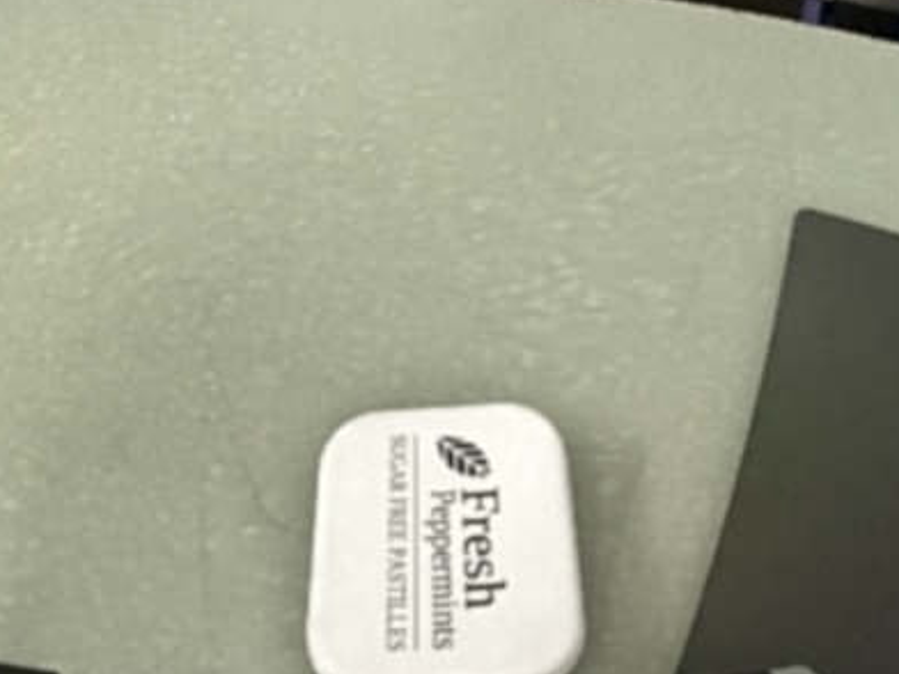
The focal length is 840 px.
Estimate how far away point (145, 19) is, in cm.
35.6
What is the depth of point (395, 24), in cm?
31.7
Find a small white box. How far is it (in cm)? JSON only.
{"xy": [416, 610], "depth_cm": 14.1}
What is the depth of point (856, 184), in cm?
22.2
